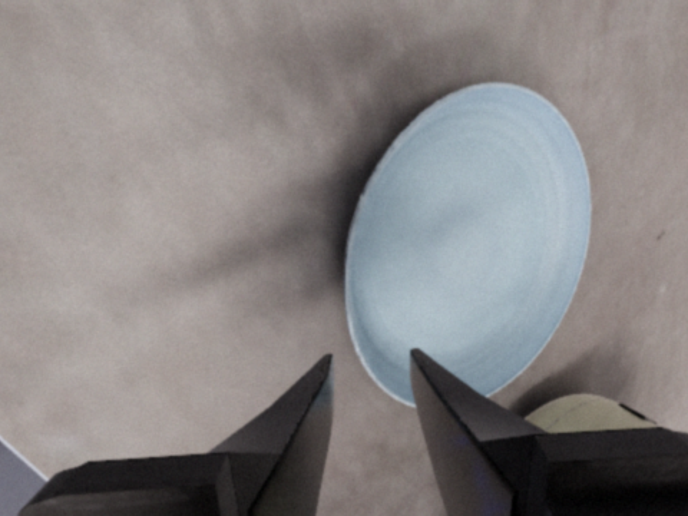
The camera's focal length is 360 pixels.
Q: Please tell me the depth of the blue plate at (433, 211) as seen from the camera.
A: 21.2 cm
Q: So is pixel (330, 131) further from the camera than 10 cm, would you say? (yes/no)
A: yes
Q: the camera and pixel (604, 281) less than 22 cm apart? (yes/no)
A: no
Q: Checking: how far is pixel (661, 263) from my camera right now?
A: 36.6 cm
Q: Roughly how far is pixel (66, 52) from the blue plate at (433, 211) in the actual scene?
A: 17.4 cm
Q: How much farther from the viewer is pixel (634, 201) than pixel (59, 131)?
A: 17.4 cm
